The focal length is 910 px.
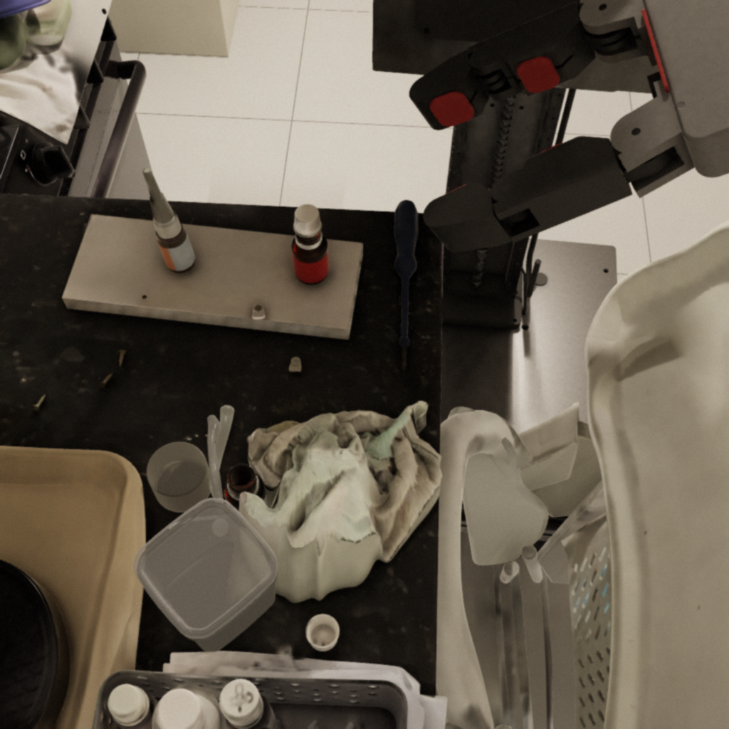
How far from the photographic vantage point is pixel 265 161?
91.71 inches

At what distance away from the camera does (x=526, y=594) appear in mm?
1751

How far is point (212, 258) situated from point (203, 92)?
175.9 cm

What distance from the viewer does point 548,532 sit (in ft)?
5.07

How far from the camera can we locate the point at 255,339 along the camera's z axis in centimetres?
82.0

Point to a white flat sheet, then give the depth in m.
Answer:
[265,659], 0.669 m

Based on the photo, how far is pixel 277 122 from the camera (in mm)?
2400

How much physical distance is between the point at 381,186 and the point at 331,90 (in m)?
0.37

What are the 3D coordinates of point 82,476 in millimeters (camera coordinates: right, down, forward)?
(-229, 91, 739)

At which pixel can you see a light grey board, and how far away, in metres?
(105, 258), 0.844 metres

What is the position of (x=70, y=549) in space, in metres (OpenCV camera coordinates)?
(-0.229, 0.145, 0.711)

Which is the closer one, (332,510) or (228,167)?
(332,510)

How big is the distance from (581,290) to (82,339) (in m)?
1.04

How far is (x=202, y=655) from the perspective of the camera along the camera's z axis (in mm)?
670

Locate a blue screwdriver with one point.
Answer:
(406, 222)

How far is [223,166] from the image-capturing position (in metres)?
2.32

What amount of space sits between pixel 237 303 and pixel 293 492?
0.23m

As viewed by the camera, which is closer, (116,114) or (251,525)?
(251,525)

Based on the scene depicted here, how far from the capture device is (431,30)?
81.0cm

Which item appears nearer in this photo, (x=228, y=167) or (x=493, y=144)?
(x=493, y=144)

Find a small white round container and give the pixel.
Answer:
(320,638)
